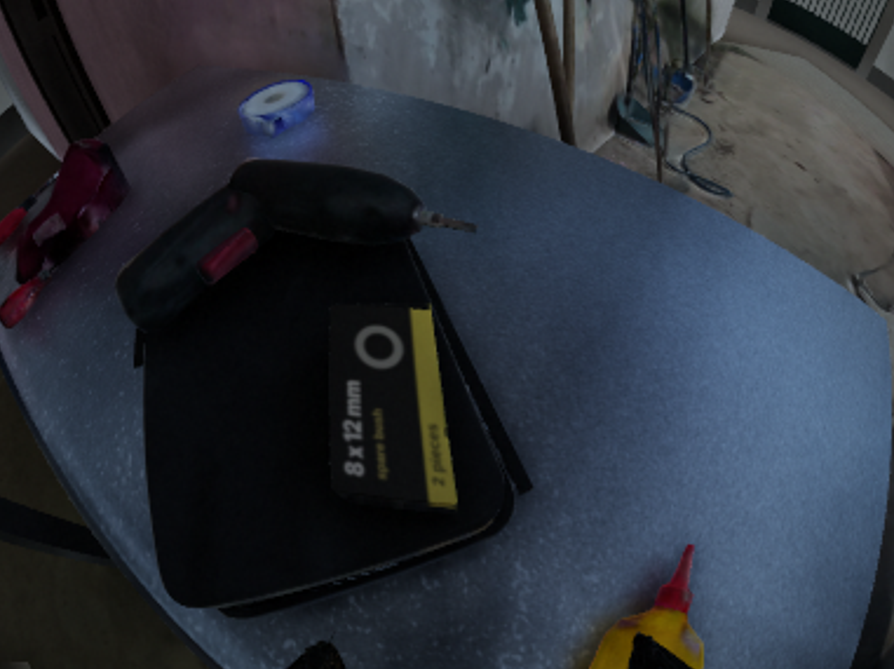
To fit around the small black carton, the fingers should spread 5 centimetres.
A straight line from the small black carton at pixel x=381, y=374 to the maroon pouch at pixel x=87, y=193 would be 43 centimetres long.
